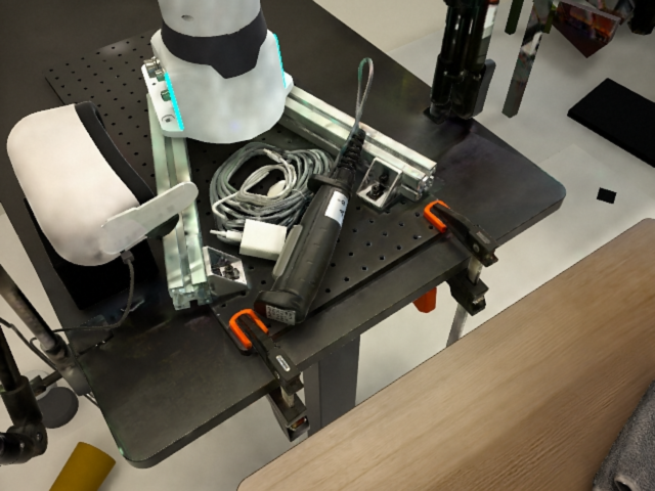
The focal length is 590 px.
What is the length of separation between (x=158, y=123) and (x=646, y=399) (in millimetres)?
651

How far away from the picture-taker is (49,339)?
57.2 cm

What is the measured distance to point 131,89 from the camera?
0.871m

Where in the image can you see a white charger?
(256, 242)

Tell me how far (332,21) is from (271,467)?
736mm

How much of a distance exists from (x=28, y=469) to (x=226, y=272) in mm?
945

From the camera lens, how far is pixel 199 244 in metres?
0.634

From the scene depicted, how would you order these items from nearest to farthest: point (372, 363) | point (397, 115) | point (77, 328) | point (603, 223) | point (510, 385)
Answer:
point (77, 328) < point (510, 385) < point (397, 115) < point (372, 363) < point (603, 223)

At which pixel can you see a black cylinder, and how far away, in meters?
(300, 270), 0.606 meters

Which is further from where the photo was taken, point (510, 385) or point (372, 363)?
point (372, 363)

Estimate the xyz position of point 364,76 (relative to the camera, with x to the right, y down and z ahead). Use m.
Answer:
(0.057, -0.259, 0.907)

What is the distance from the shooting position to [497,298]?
5.081 feet

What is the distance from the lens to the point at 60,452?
1295 millimetres

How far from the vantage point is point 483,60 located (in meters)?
0.730

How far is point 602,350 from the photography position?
659 mm

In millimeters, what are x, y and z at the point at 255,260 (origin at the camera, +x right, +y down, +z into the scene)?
(-82, 17, 671)

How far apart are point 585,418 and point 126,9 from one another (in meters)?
0.954

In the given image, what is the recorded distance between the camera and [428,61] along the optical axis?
220.6cm

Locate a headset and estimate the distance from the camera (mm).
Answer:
(58, 145), 555 mm

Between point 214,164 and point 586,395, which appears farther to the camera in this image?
point 214,164
